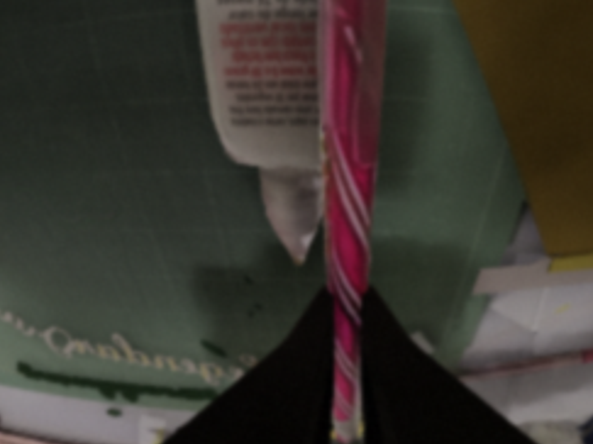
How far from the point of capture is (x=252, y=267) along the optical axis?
173 millimetres

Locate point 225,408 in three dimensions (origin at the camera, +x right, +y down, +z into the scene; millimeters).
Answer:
(-10, 25, 59)

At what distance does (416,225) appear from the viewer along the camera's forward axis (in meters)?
0.15

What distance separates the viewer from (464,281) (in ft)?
0.56

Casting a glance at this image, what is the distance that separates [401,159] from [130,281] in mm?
119

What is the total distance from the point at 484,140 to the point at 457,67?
2.6 cm

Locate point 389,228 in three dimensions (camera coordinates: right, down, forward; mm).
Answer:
(31, 2, 154)

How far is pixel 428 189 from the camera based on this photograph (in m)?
0.14

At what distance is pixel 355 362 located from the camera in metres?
0.13

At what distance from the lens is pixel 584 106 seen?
0.11 m

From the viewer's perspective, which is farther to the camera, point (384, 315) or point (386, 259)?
point (386, 259)

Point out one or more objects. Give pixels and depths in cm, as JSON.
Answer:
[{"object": "gold sheet", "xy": [555, 54], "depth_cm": 10.3}]

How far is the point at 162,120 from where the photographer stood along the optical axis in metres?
0.13

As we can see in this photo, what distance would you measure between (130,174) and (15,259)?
0.08m

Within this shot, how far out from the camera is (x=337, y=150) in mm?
76

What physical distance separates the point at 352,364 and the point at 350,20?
95mm

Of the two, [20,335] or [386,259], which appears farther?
[20,335]

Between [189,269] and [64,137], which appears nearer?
[64,137]
